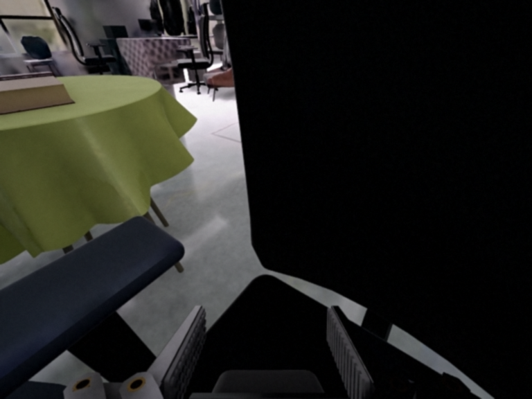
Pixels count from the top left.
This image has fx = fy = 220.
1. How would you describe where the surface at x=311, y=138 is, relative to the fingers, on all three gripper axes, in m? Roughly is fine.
0.05 metres to the right, then 0.14 metres up, then 0.09 metres forward.
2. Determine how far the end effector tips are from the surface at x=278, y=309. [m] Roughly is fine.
Approximately 0.25 metres.
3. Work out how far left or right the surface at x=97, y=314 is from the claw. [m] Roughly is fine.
0.14 metres to the left.
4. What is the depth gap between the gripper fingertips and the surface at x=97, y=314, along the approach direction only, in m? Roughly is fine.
Approximately 0.03 metres.
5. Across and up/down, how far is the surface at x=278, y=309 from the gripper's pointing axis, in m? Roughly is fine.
0.02 metres to the right, then 0.12 metres down.
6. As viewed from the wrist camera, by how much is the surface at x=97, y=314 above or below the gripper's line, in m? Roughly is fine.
0.02 metres down.
